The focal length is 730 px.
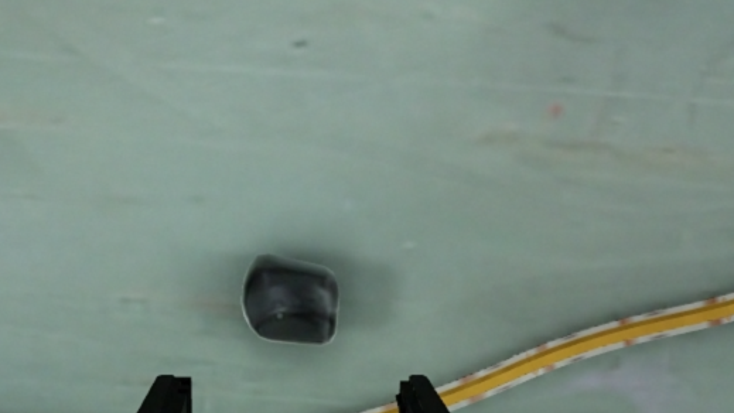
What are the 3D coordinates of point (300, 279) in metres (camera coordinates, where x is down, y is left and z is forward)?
(0.019, 0.019, 0.199)

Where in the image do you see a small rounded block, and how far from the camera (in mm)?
[307,318], 201 mm

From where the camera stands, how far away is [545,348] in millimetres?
223

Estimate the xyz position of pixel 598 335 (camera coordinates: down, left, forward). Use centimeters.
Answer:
(3.6, -6.5, 22.3)

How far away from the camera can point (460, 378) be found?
0.730 feet

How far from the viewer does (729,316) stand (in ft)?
0.747

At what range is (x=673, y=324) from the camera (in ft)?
0.738

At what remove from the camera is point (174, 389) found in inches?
5.79

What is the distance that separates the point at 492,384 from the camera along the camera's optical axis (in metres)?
0.222

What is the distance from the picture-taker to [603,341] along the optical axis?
22.3 cm

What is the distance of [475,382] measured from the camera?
0.222 m
